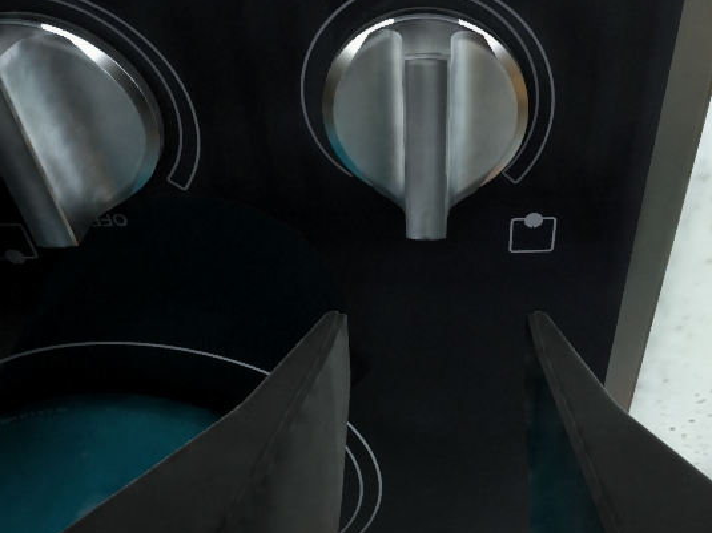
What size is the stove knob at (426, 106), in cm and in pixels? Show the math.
True size ≈ 4.1 cm
Edge pixels: (360, 28), (489, 180)
Apparent size = √((489 − 360)² + (180 − 28)²) = 199 px
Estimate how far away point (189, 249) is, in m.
0.170
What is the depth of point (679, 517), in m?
0.058
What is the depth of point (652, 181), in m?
0.162
